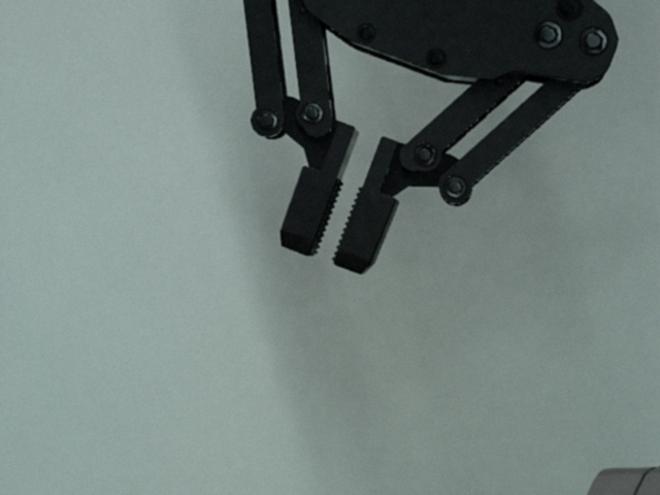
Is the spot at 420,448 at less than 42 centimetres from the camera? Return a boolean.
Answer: False
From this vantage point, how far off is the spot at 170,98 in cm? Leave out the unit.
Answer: 65.7
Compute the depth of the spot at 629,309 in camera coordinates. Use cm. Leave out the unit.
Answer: 64.7
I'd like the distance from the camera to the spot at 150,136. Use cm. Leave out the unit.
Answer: 65.1
